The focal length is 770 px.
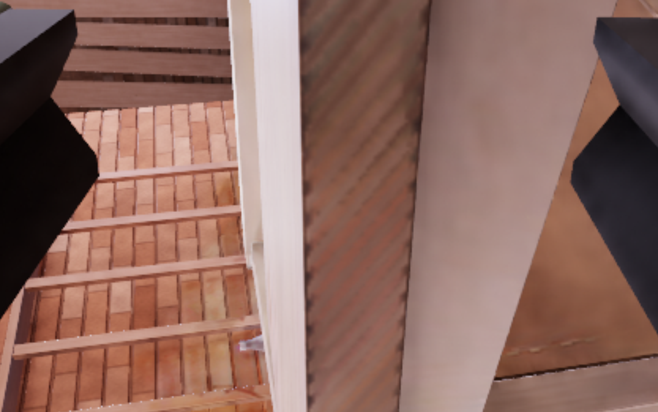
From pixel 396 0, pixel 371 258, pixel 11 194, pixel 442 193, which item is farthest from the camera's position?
pixel 442 193

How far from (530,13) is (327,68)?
0.059 m

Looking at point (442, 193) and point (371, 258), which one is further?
point (442, 193)

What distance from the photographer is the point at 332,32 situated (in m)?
0.105

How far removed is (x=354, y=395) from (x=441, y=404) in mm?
111

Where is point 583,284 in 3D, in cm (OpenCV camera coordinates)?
(11.9, 3.7, 35.7)

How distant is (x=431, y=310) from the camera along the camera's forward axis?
0.689ft

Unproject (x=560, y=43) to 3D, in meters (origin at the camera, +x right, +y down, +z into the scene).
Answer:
(0.047, -0.033, 0.154)

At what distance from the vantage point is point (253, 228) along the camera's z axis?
0.969m

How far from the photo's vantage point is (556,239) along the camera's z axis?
0.378 metres

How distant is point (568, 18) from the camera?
0.150 meters

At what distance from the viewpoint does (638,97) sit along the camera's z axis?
7.8cm

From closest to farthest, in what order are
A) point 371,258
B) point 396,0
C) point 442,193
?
1. point 396,0
2. point 371,258
3. point 442,193

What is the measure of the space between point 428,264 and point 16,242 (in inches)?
5.21

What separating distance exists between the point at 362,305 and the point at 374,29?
0.050m

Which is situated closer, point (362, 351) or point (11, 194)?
point (11, 194)

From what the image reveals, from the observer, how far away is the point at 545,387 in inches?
12.45

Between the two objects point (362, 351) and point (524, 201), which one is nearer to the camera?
point (362, 351)

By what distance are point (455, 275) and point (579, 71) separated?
0.065 m

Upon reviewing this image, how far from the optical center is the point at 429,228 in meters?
0.186

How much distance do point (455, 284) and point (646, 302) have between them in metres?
0.132

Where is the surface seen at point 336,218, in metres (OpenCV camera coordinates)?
(0.001, 0.002, 0.122)

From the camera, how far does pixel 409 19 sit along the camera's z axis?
105mm
